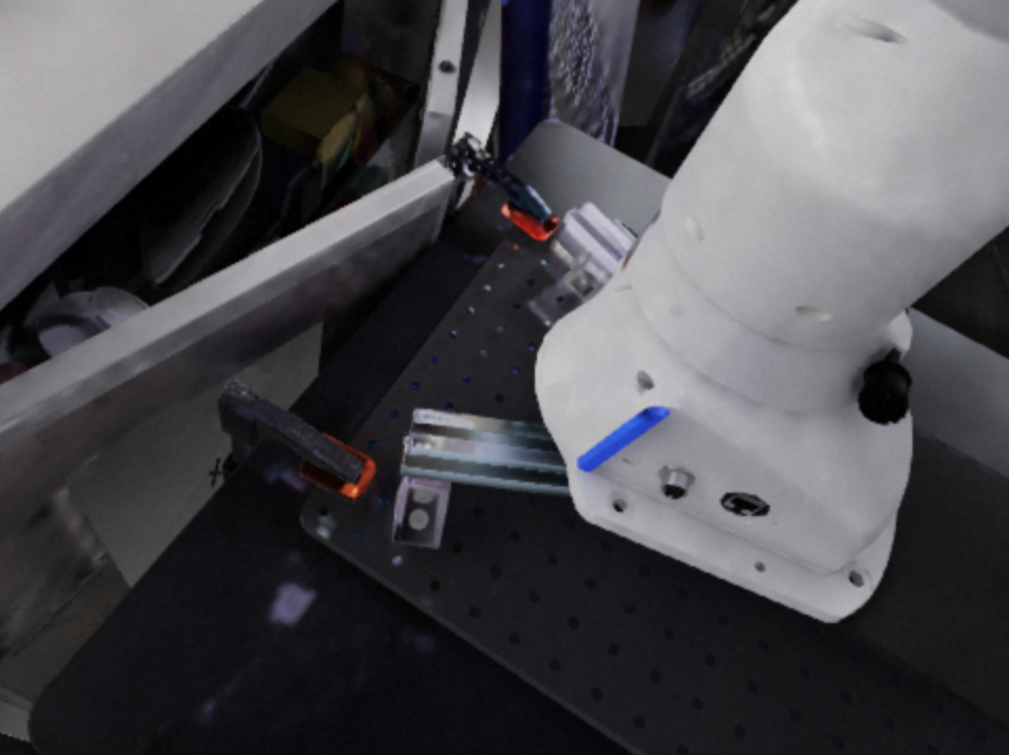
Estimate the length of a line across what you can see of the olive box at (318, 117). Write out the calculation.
Physical size ≈ 11.7 cm
Endpoints: (284, 88), (354, 148)
Size in the image = √((354 − 284)² + (148 − 88)²) = 92 px
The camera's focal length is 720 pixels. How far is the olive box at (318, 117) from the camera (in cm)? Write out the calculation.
Distance from the camera = focal length × physical size / size in the image = 720 × 11.7 / 92 = 91.6 cm
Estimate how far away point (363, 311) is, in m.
0.567
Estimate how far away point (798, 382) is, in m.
0.304
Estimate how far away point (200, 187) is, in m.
0.656
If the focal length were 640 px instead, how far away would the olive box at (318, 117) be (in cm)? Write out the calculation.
Distance from the camera = focal length × physical size / size in the image = 640 × 11.7 / 92 = 81.4 cm
